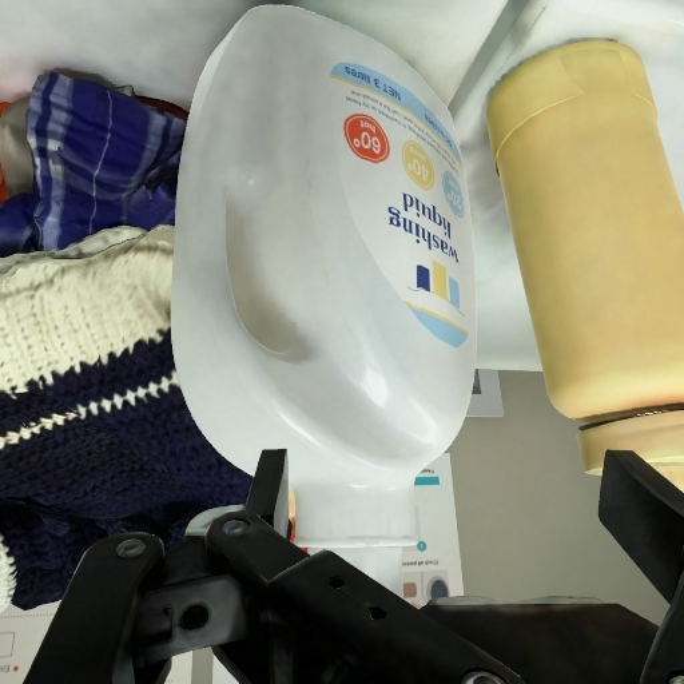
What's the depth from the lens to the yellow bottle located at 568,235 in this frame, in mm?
~304 mm

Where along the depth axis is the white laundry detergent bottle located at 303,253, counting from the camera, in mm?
~266 mm

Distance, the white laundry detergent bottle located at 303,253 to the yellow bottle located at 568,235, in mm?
~142 mm

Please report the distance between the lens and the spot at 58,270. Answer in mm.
~319 mm

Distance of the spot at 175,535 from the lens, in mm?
~423 mm

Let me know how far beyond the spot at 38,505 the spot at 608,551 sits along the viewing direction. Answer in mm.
~620 mm

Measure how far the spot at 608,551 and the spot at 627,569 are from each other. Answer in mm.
~45 mm

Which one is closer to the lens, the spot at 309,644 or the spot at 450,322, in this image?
the spot at 309,644

